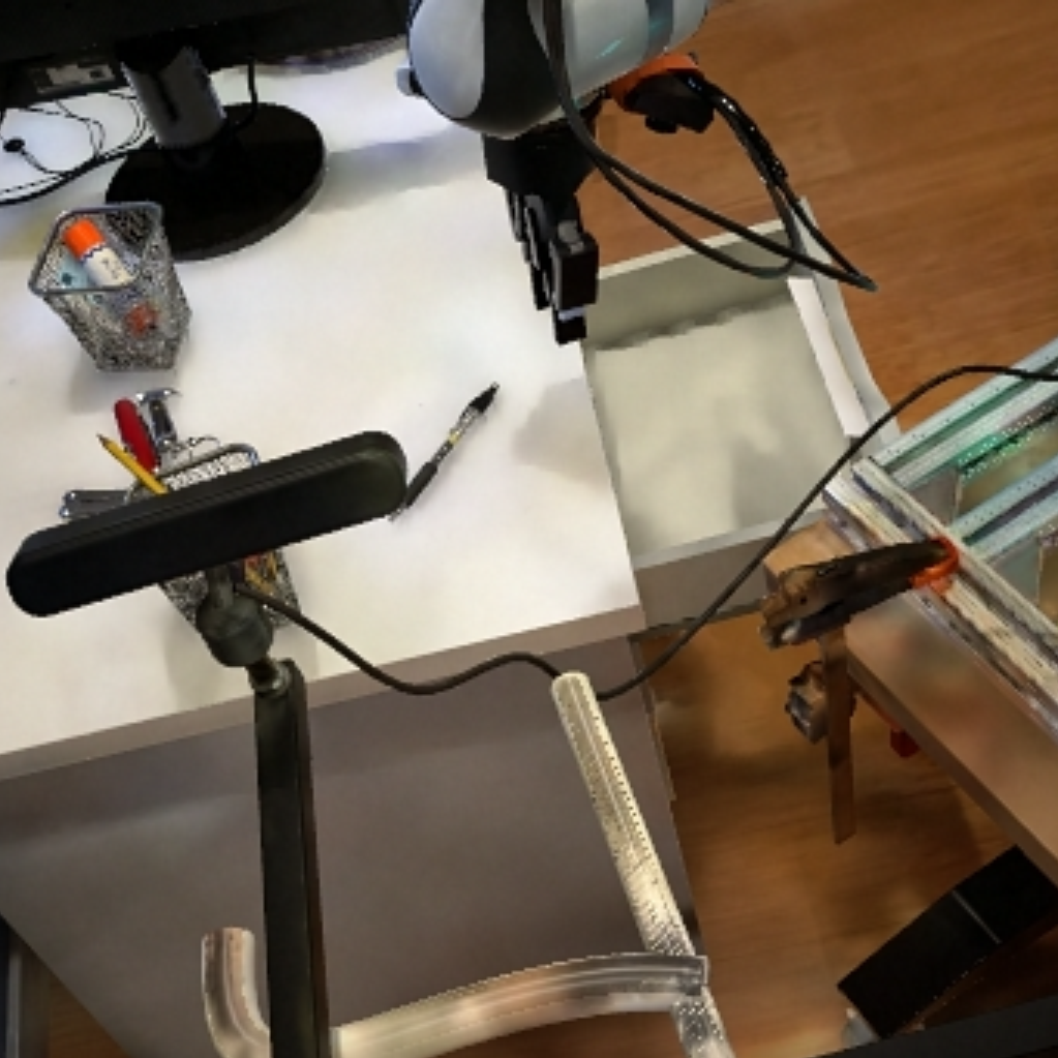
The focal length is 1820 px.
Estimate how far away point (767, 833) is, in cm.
192.7
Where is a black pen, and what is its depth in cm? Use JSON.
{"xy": [432, 460], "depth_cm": 134.6}
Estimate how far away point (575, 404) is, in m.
1.362
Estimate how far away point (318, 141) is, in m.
1.606
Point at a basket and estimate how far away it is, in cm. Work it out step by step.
Position in the image: (119, 358)
Edge pixels: (85, 205), (129, 371)
Apparent size = √((129 - 85)² + (371 - 205)²) = 172 px
Actual size ≈ 13.9 cm
Depth = focal length × actual size / apparent size = 1820 × 13.9 / 172 = 147.1 cm
